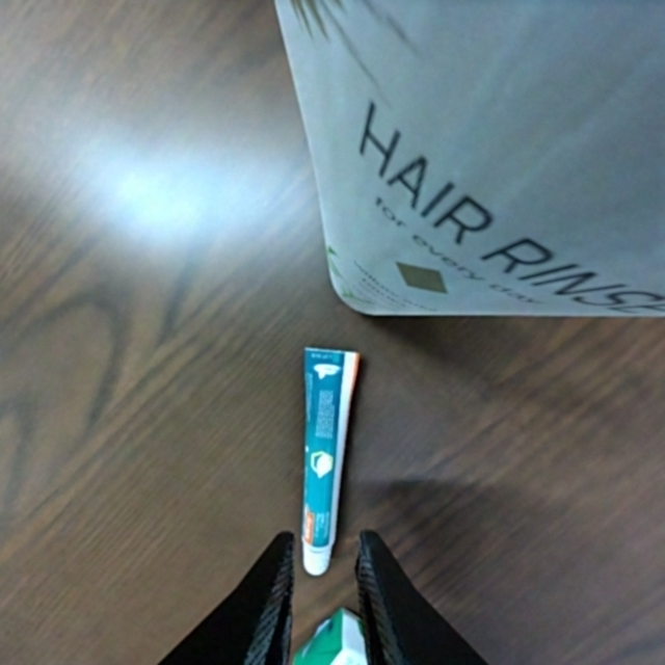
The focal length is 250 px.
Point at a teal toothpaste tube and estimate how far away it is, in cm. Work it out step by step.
Pixel: (324, 382)
Opposite edges: (328, 548), (332, 351)
Size in the image = √((332 − 328)² + (548 − 351)²) = 197 px
Actual size ≈ 12.4 cm
Depth = focal length × actual size ÷ size in the image = 250 × 12.4 ÷ 197 = 15.7 cm
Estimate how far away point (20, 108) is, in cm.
14.8
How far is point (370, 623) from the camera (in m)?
0.072
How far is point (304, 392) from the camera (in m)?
0.166
